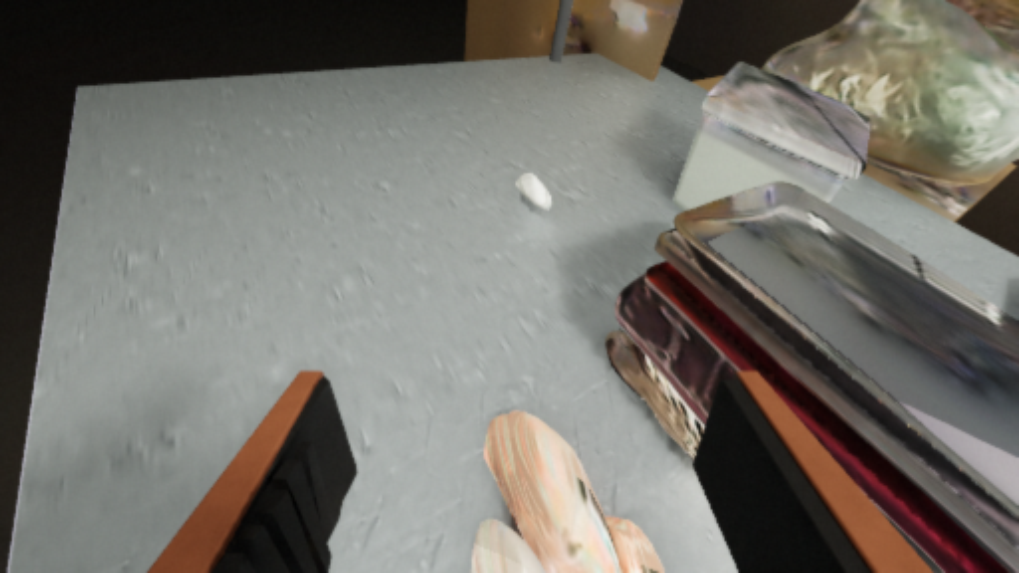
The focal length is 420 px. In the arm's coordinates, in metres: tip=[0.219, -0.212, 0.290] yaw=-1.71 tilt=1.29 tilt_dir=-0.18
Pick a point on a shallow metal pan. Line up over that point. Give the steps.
Shallow metal pan: pixel (836, 277)
Spot straight below the gripper: below the image
Error right in the image ~ 0.303 m
Error up in the image ~ 0.221 m
Image right, in the arm's axes = (cos(yaw), sin(yaw)) = (cos(-1.71), sin(-1.71)) = (-0.139, -0.990)
Image up, in the arm's axes = (-sin(yaw), cos(yaw)) = (0.990, -0.139)
Move = error right * image right + error up * image up = 0.303 * (-0.139, -0.990) + 0.221 * (0.990, -0.139) = (0.177, -0.331) m
New position = tip + move = (0.219, -0.212) + (0.177, -0.331) = (0.396, -0.543) m
Length of the move = sqrt(0.177**2 + (-0.331)**2) = 0.375 m
Lined up before the move (within 0.02 m)? 0.375 >= 0.02, so no
